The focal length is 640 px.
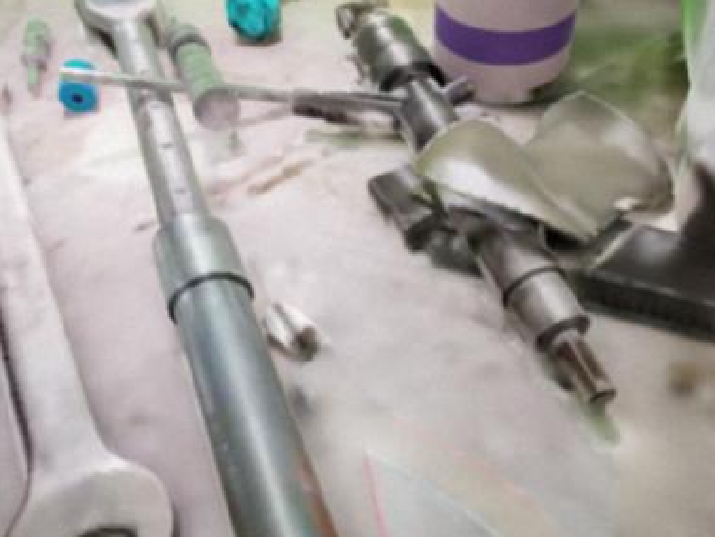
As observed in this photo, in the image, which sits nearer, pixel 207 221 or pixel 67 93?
pixel 207 221

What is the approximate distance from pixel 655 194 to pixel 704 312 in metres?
0.055

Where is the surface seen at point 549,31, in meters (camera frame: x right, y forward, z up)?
(0.083, 0.275, 0.102)

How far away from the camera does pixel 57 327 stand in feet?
0.747

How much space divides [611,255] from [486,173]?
0.053 metres

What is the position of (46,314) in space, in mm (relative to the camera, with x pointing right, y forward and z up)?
(-109, 232, -16)

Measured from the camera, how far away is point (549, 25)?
0.273 metres

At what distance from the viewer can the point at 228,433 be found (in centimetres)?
17.6

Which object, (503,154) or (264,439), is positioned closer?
(264,439)

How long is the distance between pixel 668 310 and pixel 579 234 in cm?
4.0

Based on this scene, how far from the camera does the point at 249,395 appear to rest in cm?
18.1

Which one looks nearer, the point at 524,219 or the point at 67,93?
the point at 524,219

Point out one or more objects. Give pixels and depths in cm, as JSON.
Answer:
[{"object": "grey ratchet wrench", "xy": [275, 492], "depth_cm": 16.2}, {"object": "grey curved sheet", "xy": [581, 196], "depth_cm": 23.2}, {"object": "dark grey injector assembly", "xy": [374, 33], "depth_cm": 29.1}]

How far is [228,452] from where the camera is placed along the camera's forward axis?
0.173m

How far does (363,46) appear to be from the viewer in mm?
293

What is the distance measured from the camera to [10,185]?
0.915 feet

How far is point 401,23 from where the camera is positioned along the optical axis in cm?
29.4

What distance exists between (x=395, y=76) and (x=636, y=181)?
10.8cm
